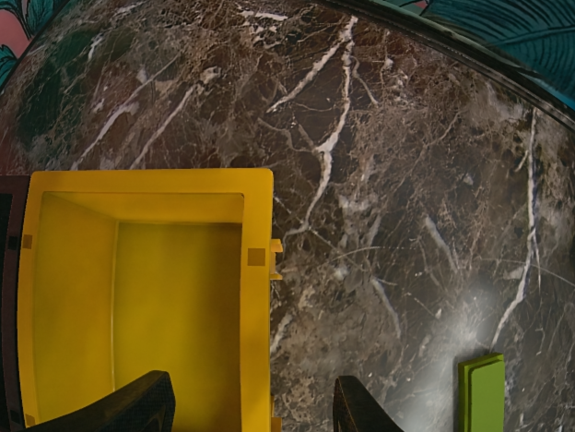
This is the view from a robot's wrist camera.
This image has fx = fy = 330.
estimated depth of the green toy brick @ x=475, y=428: 161 millimeters.
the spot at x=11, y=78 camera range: 233 millimeters.
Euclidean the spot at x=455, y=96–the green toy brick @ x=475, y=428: 237 millimeters.
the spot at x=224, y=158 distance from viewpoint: 213 millimeters.
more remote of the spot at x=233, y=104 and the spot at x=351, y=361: The spot at x=233, y=104.
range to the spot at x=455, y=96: 222 millimeters.
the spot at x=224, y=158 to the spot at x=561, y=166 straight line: 270 millimeters.
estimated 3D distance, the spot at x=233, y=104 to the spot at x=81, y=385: 204 millimeters.
